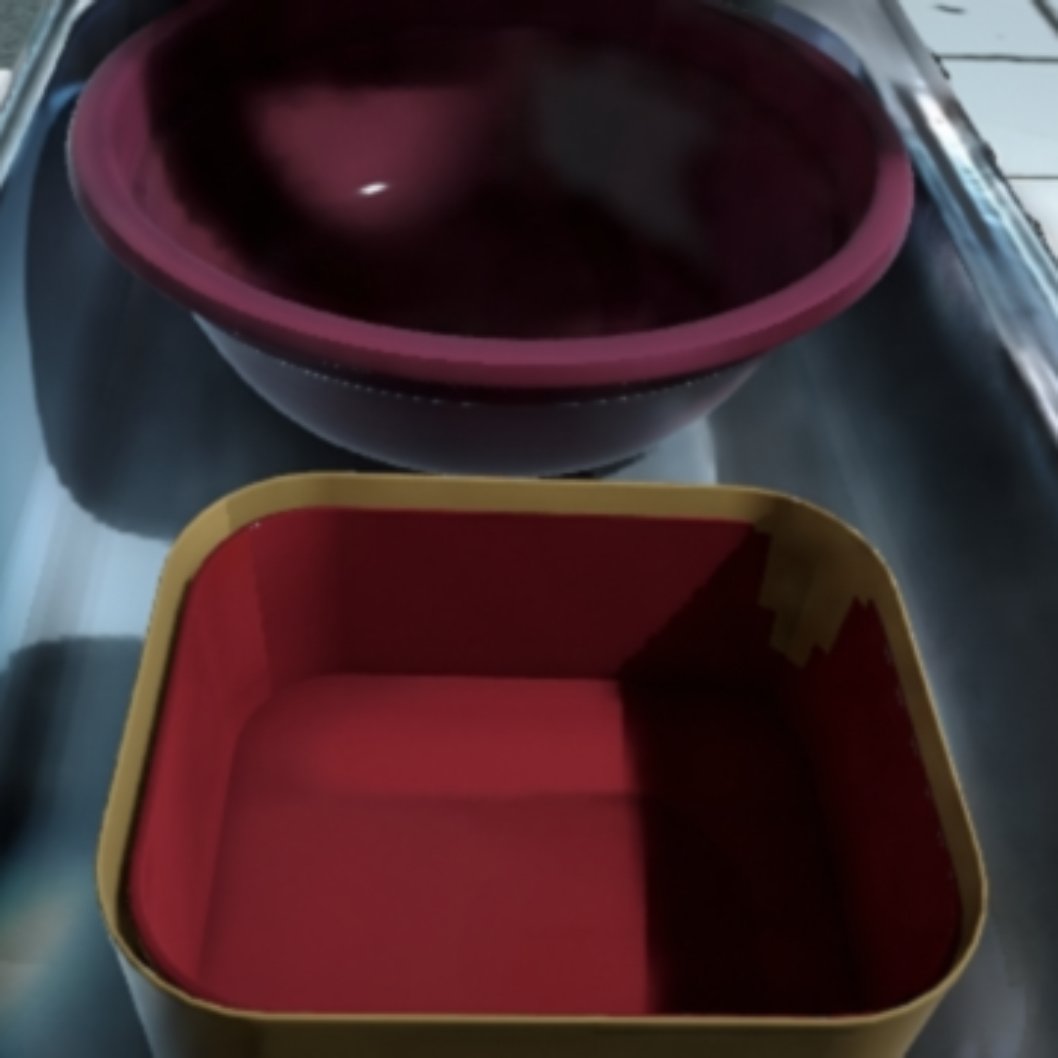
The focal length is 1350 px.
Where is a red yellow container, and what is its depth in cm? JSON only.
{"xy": [800, 571], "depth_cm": 40.9}
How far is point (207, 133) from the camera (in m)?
0.596
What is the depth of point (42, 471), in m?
0.497
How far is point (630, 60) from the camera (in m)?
0.649
